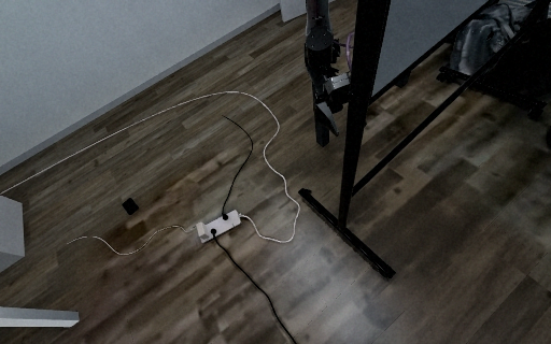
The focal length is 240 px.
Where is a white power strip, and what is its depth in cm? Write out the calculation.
Position in the image: (224, 226)
Edge pixels: (198, 235), (239, 219)
Size in pixels = √((239 - 198)² + (235 - 219)²) = 44 px
Actual size ≈ 22.7 cm
Distance = focal length × actual size / size in pixels = 240 × 22.7 / 44 = 123.8 cm
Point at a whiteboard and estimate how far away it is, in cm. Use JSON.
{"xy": [387, 25], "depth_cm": 37.7}
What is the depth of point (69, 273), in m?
1.367
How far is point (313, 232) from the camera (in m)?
1.219
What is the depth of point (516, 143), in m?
1.258
